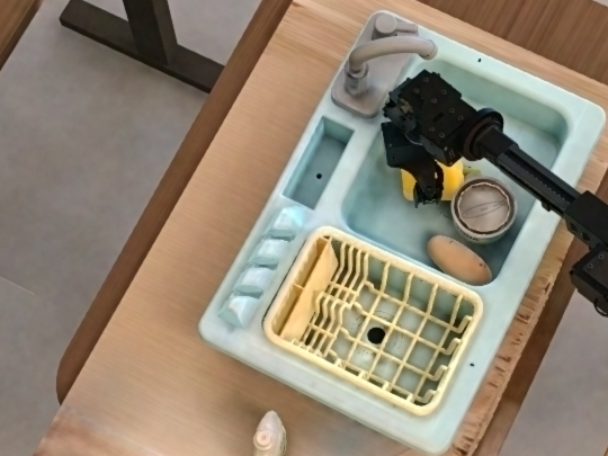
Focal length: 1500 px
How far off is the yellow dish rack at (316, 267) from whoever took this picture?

4.7 feet, roughly.

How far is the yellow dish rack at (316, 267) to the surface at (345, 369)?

About 0.4 feet apart.

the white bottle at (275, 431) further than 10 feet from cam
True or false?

False.

